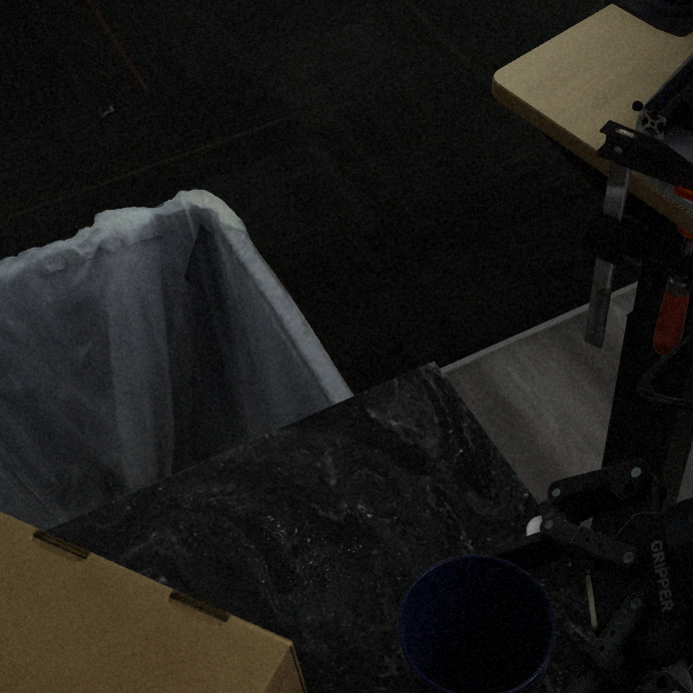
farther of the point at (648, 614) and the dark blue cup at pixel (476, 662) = dark blue cup at pixel (476, 662)
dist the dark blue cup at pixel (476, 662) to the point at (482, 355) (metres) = 1.30
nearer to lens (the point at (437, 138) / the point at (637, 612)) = point at (637, 612)
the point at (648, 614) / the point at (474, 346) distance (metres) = 1.45
